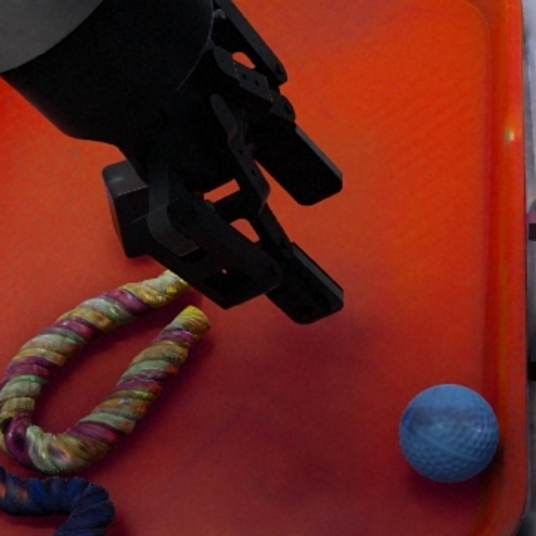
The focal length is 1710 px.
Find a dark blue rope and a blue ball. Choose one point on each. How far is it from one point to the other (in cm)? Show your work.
Dark blue rope: at (54, 501), depth ≈ 70.4 cm
Blue ball: at (439, 420), depth ≈ 68.6 cm
Gap in the image plane ≈ 16.1 cm
Depth gap = 70.4 - 68.6 = 1.8 cm
Total distance = √(gap in the image plane² + depth gap²) = √(16.1² + 1.8²) = 16.2 cm
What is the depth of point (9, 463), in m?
0.738
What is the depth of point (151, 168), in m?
0.613
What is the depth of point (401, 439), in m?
0.701
